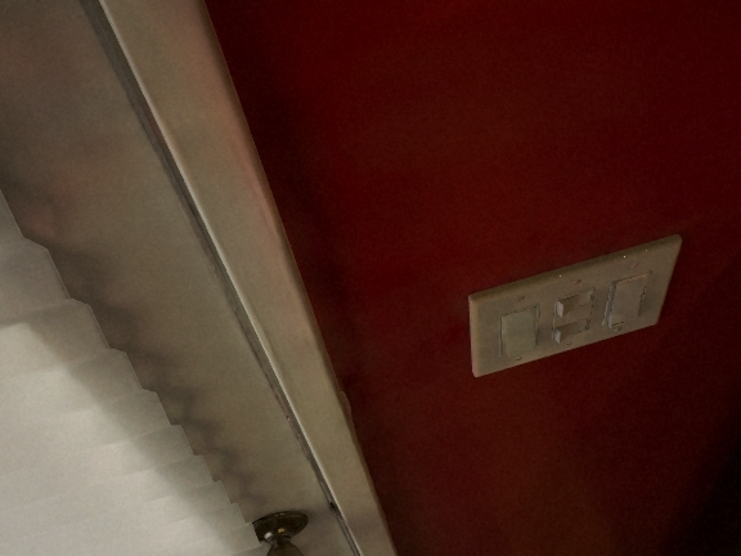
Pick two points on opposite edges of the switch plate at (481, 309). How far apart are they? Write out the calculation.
Physical size ≈ 17.0 cm
Edges: (471, 336), (671, 278)
Size in the image = sqrt((671 - 471)^2 + (336 - 278)^2) = 208 px
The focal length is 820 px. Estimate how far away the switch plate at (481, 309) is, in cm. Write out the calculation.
Depth = focal length * physical size / size in the image = 820 * 17.0 / 208 = 67.0 cm
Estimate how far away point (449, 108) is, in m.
0.464
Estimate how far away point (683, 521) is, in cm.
129.8
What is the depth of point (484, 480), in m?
0.934
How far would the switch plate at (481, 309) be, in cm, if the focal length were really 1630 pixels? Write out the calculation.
Depth = focal length * physical size / size in the image = 1630 * 17.0 / 208 = 133.2 cm
